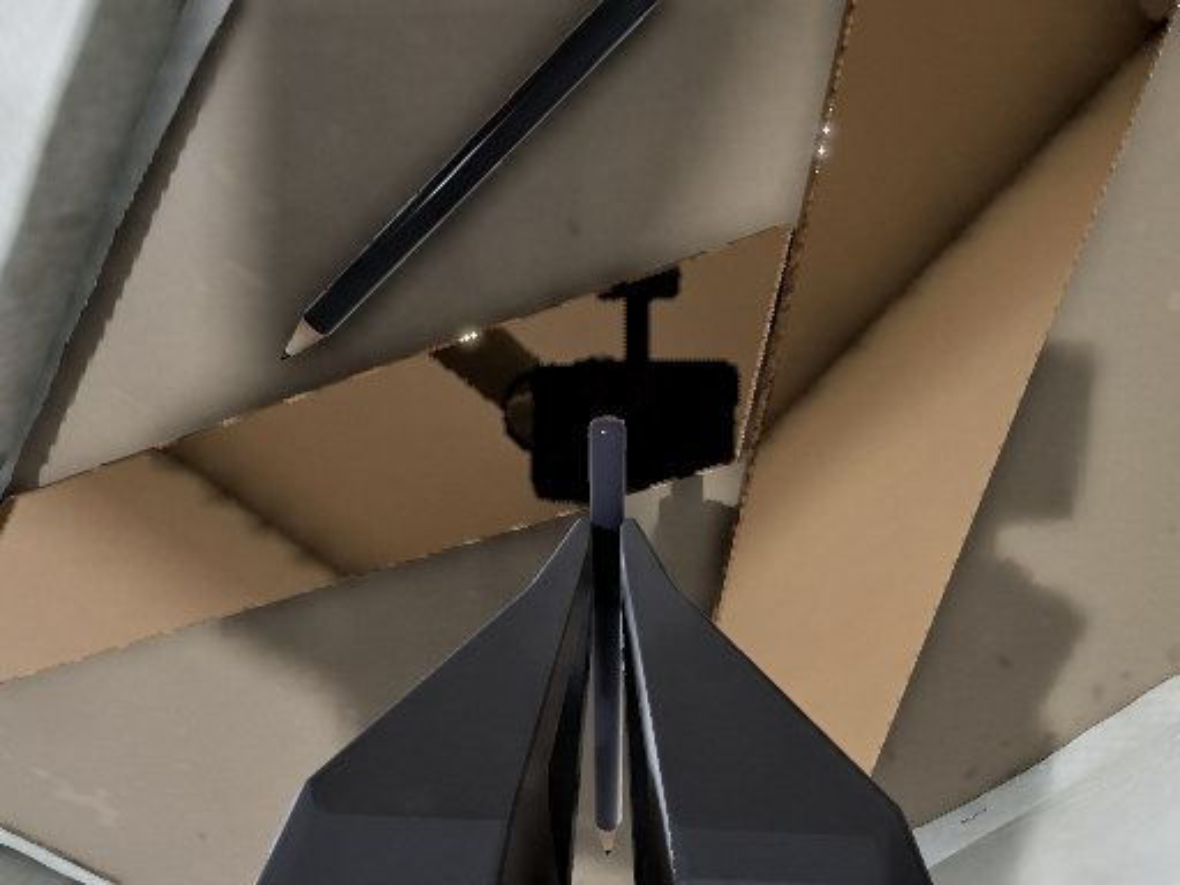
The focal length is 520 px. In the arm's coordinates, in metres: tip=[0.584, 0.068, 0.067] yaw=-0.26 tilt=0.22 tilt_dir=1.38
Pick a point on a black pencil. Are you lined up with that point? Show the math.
Black pencil: pixel (558, 65)
Where the gripper would land: (611, 486)
Gap right in the picture: about -0.011 m
Gap up in the picture: about 0.097 m
Picture right, in the arm's axes = (cos(yaw), sin(yaw)) = (cos(-0.26), sin(-0.26)) = (0.966, -0.257)
Picture up, in the arm's axes = (-sin(yaw), cos(yaw)) = (0.257, 0.966)
Move = gap right * picture right + gap up * picture up = -0.011 * (0.966, -0.257) + 0.097 * (0.257, 0.966) = (0.014, 0.097) m
New position = tip + move = (0.584, 0.068) + (0.014, 0.097) = (0.598, 0.165) m
Length of the move = sqrt(0.014^2 + 0.097^2) = 0.098 m
Lined up (within 0.02 m)? 0.098 >= 0.02, so no
